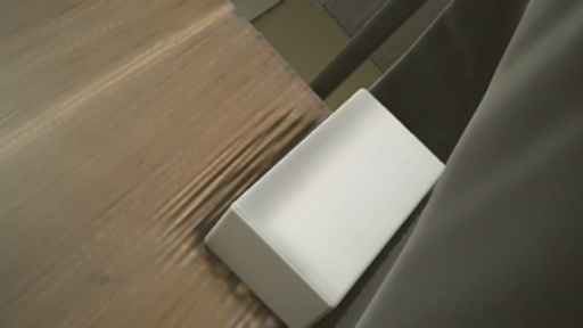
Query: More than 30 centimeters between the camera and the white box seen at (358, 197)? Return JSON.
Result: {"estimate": true}
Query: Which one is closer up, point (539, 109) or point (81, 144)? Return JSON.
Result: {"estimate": "point (539, 109)"}
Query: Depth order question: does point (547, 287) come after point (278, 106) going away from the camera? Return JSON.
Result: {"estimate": false}
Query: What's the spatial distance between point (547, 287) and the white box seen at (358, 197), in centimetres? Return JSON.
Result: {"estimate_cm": 27.1}
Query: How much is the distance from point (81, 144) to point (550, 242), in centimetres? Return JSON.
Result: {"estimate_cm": 29.4}
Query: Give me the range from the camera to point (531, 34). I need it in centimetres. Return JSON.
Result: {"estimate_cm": 34.8}
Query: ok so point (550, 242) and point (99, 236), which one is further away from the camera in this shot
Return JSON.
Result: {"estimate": "point (99, 236)"}
